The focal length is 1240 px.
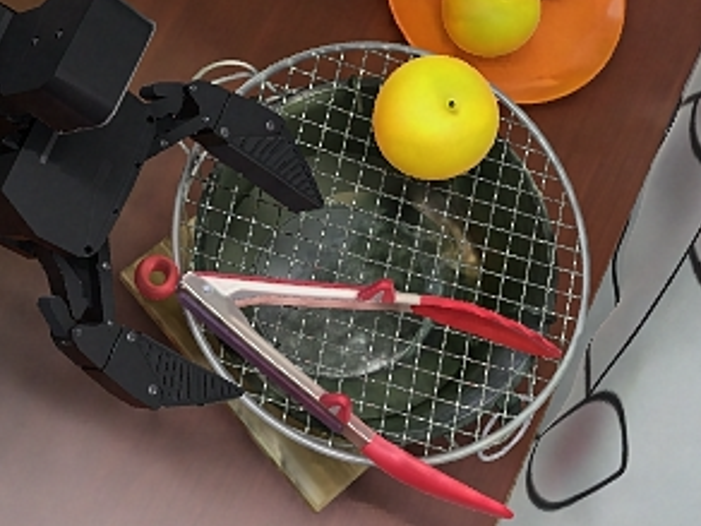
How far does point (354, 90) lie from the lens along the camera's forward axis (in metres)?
0.761

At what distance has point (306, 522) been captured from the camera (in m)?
0.869

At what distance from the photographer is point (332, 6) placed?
38.09 inches

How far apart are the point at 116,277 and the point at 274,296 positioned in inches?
8.13

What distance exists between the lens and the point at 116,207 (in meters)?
0.563

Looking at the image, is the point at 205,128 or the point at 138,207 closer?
the point at 205,128

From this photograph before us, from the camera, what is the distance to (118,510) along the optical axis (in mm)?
839

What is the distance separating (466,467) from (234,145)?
383 mm

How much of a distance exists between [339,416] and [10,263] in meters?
0.308

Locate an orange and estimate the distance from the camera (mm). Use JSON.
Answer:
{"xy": [452, 126], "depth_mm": 709}

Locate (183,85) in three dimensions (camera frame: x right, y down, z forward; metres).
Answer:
(-0.082, -0.087, 0.610)

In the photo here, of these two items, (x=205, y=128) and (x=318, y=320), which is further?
(x=318, y=320)

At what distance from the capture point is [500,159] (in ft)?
2.632

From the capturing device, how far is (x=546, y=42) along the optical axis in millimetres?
1002

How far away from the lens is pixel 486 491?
90.7 centimetres

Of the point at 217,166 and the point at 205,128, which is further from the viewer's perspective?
the point at 217,166

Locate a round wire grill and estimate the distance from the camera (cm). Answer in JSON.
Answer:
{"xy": [548, 152], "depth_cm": 78.4}

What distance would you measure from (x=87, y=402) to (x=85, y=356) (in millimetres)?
292

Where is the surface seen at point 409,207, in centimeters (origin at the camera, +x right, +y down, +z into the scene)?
(4.0, -3.8, 85.5)
